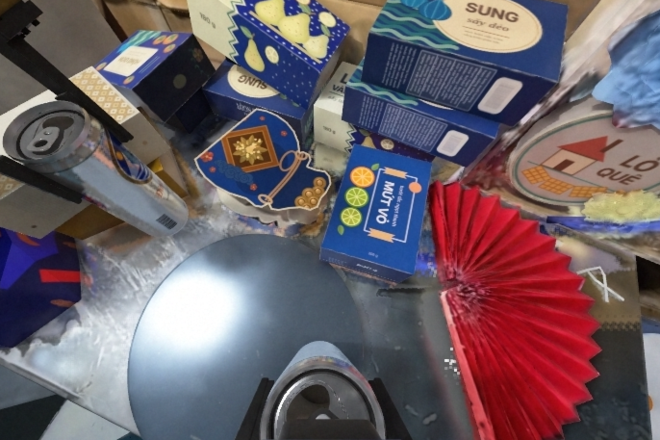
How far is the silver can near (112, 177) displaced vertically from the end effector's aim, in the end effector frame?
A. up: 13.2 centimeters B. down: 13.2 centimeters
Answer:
A.
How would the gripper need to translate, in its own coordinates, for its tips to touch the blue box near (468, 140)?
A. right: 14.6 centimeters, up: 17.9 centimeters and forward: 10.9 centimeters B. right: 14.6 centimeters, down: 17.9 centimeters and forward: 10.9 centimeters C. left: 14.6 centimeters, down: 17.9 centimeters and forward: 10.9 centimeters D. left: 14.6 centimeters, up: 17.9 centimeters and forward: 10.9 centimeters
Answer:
A.
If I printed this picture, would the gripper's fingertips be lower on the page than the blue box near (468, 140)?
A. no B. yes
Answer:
B.
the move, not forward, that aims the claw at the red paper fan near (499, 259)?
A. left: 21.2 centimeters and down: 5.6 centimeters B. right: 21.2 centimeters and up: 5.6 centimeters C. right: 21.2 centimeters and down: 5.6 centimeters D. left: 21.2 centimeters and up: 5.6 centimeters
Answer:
B.
